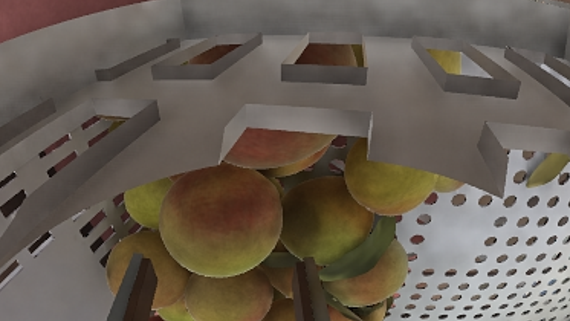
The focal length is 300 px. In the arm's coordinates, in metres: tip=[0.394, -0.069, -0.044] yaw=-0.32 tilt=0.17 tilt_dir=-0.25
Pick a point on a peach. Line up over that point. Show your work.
Peach: pixel (204, 226)
Where the gripper would land: (221, 263)
Error right in the image ≈ -0.004 m
Error up in the image ≈ 0.016 m
Image right, in the arm's axes = (cos(yaw), sin(yaw)) = (cos(-0.32), sin(-0.32)) = (0.949, -0.315)
Image up, in the arm's axes = (-sin(yaw), cos(yaw)) = (0.315, 0.949)
Move = error right * image right + error up * image up = -0.004 * (0.949, -0.315) + 0.016 * (0.315, 0.949) = (0.001, 0.016) m
Goal = tip + move = (0.394, -0.069) + (0.001, 0.016) = (0.395, -0.053) m
Distance to move = sqrt(0.001^2 + 0.016^2) = 0.016 m
Lined up already (within 0.02 m)? 0.016 < 0.02, so yes
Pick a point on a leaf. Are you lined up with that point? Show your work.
Leaf: pixel (346, 265)
Where the gripper would land: (221, 263)
Error right in the image ≈ 0.067 m
Error up in the image ≈ -0.037 m
Image right, in the arm's axes = (cos(yaw), sin(yaw)) = (cos(-0.32), sin(-0.32)) = (0.949, -0.315)
Image up, in the arm's axes = (-sin(yaw), cos(yaw)) = (0.315, 0.949)
Move = error right * image right + error up * image up = 0.067 * (0.949, -0.315) + (-0.037) * (0.315, 0.949) = (0.052, -0.056) m
Goal = tip + move = (0.394, -0.069) + (0.052, -0.056) = (0.446, -0.125) m
Distance to move = sqrt(0.052^2 + (-0.056)^2) = 0.076 m
Lined up (within 0.02 m)? 0.076 >= 0.02, so no
